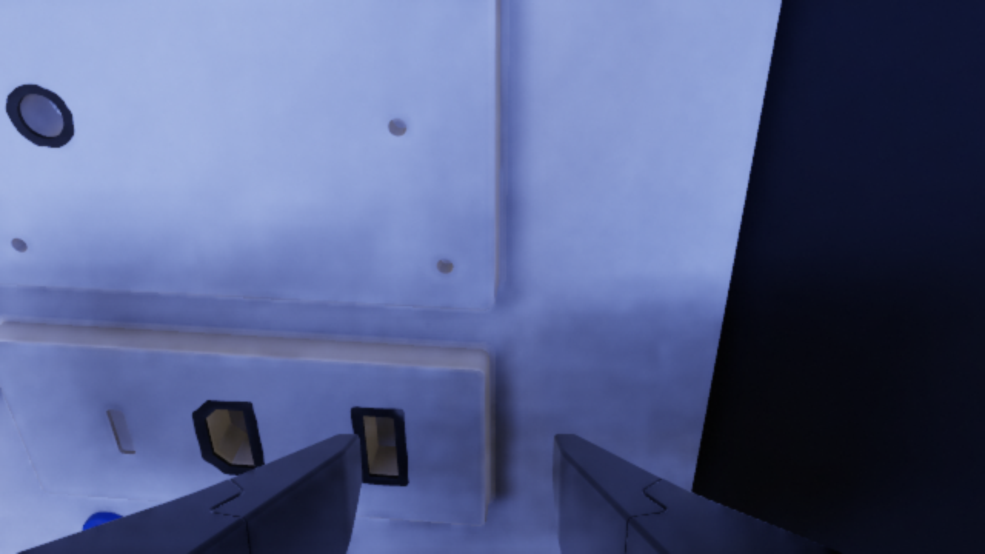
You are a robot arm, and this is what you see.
For the fingers to point straight at the spot at pixel (896, 462), how much horizontal and vertical travel is needed? Use inches. Format: JSON Use signs: + is right and up. Answer: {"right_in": 4.2, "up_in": -1.1}
For the next grasp on the spot at pixel (177, 385), shift left or shift right? Format: JSON Answer: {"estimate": "left"}
Is the spot at pixel (774, 405) located at the right of the gripper, in this picture? Format: JSON Answer: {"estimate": true}
How much reach is still needed along the approach axis to get level with the spot at pixel (774, 405)? Use inches. Format: JSON Answer: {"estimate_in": 1.5}
